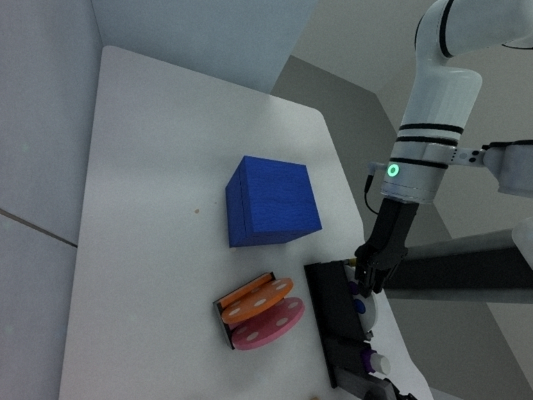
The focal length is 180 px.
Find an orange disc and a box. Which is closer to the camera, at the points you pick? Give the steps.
Orange disc: pixel (274, 294), depth ≈ 22.6 cm
Box: pixel (259, 199), depth ≈ 25.5 cm
Depths: 22.6 < 25.5
Closer to the camera: orange disc
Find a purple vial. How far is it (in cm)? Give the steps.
Location: (376, 364)
Opposite edges: (371, 372), (377, 353)
Apparent span = √((377 - 371)² + (372 - 353)²) = 20 px
True span ≈ 2.6 cm
Depth = focal length · true span / apparent span = 180 · 2.6 / 20 = 23.4 cm
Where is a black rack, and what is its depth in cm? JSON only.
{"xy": [333, 328], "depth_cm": 32.3}
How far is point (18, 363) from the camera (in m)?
0.144
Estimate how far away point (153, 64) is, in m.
0.407
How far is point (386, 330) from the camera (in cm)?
40.4
